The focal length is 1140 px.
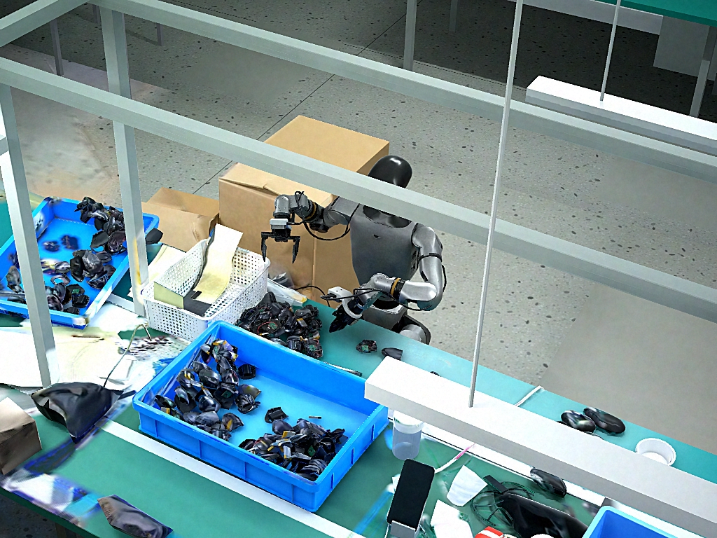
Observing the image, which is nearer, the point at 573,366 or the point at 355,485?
the point at 355,485

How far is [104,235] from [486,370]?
49.97 inches

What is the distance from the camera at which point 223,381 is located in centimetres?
319.0

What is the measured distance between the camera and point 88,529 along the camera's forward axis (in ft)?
9.301

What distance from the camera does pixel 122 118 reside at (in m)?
2.429

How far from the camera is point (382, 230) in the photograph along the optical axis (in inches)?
131.34

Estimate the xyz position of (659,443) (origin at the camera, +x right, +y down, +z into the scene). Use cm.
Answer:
(81.4, 47.3, 308.3)

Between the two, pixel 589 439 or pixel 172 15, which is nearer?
pixel 589 439

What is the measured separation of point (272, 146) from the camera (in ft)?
7.552

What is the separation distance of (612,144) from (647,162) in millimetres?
81

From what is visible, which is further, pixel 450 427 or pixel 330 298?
pixel 330 298

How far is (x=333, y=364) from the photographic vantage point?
335.3 centimetres

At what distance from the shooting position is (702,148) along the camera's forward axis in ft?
8.287

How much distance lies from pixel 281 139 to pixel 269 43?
65.49 inches

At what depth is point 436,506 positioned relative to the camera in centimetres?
292.7

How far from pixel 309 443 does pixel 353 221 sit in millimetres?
723

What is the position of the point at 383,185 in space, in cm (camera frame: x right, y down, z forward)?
(4.8, -16.2, 219.9)
